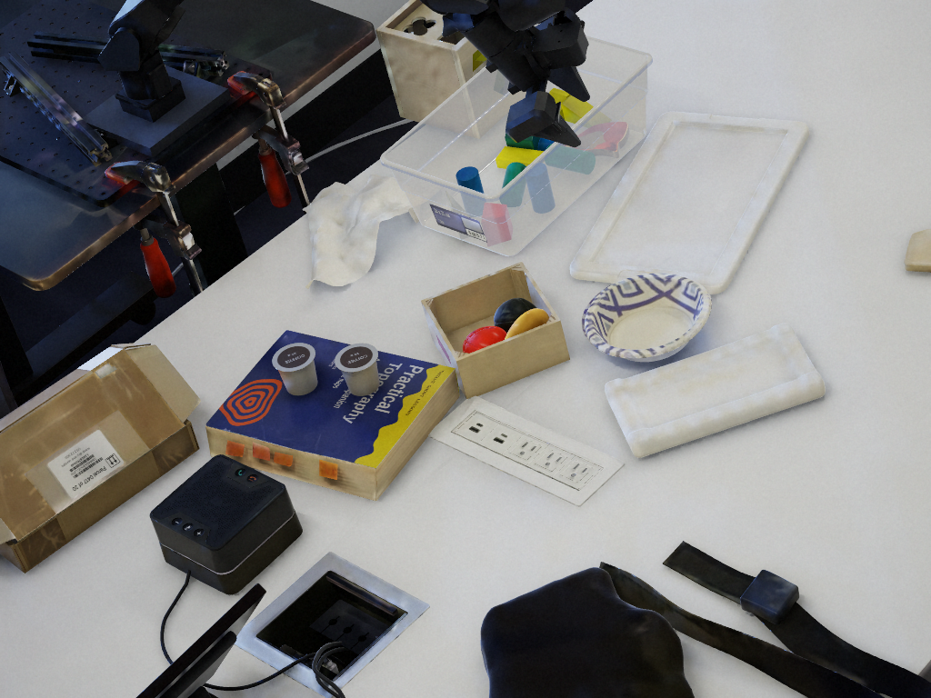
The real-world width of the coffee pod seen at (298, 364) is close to 4 cm.
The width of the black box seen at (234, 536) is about 15 cm.
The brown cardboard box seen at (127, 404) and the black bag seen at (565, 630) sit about 67 cm from each other.
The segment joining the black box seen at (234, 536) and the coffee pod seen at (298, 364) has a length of 26 cm.
